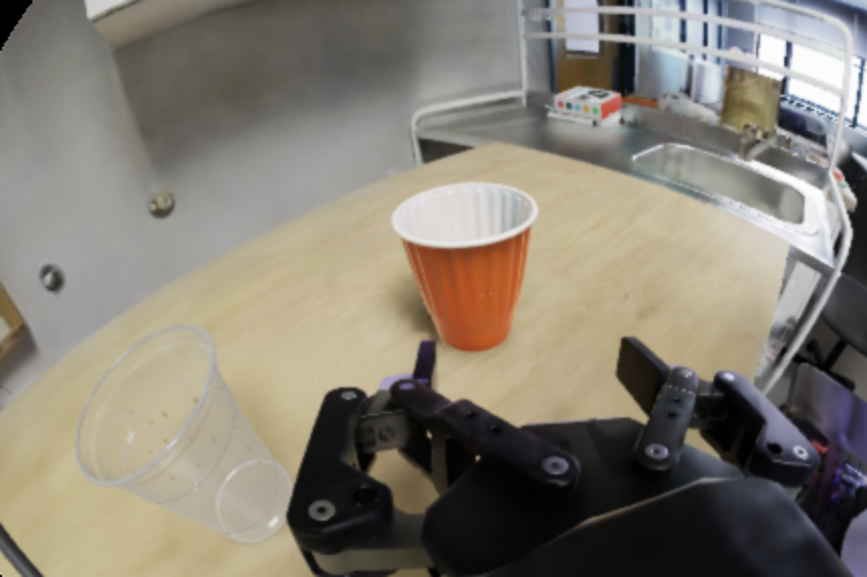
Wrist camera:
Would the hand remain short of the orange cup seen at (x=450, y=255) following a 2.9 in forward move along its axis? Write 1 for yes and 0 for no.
0
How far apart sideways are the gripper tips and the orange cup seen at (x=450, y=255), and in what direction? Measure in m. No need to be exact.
0.04 m to the left
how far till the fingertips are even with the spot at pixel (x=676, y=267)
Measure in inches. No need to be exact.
7 in
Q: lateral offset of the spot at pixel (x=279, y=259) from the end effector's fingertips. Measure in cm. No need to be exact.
28 cm to the left
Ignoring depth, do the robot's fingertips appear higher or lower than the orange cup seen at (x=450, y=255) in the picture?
lower
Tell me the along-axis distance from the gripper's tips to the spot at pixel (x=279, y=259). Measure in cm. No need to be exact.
29 cm
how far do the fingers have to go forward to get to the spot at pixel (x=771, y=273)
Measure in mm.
162 mm
